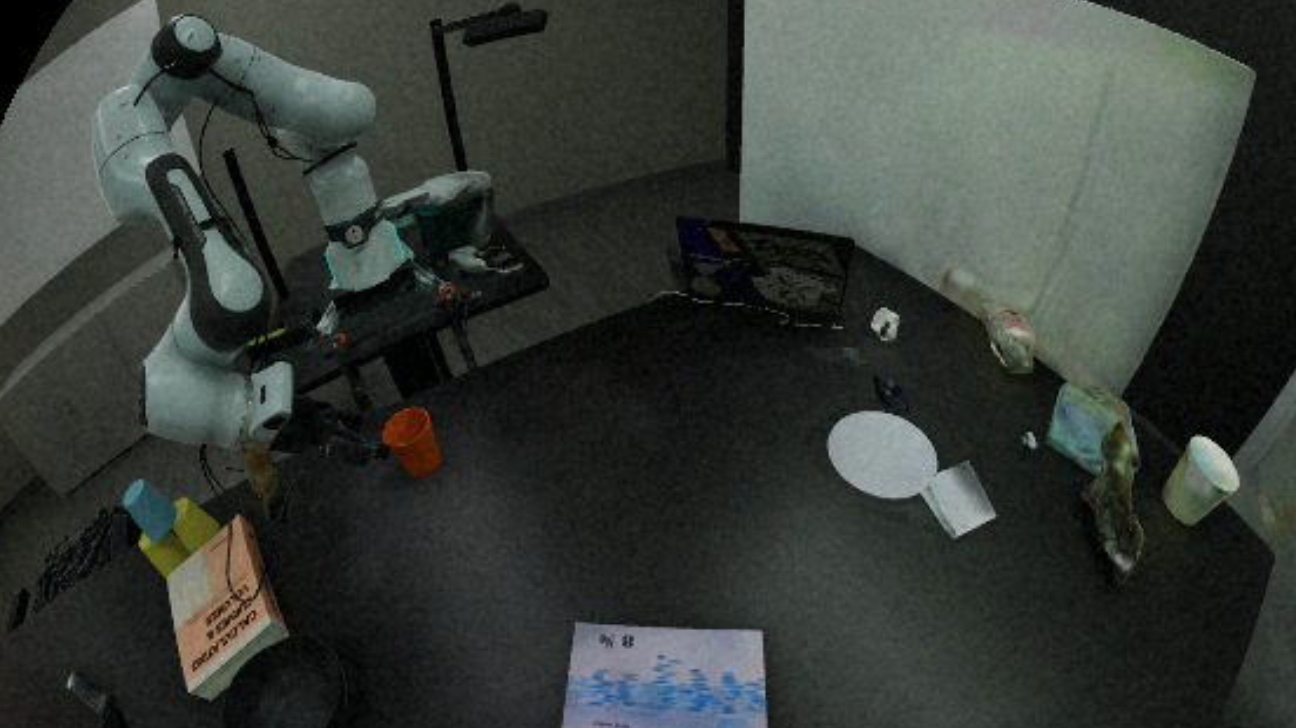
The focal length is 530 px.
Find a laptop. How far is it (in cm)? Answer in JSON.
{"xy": [822, 282], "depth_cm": 90.9}
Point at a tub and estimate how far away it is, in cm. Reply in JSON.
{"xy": [1193, 499], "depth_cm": 58.7}
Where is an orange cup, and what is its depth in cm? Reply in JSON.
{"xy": [416, 456], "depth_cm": 68.3}
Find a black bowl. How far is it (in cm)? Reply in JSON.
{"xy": [308, 708], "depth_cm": 44.9}
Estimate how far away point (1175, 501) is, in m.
0.628
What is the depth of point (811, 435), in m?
0.772
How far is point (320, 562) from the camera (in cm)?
61.3
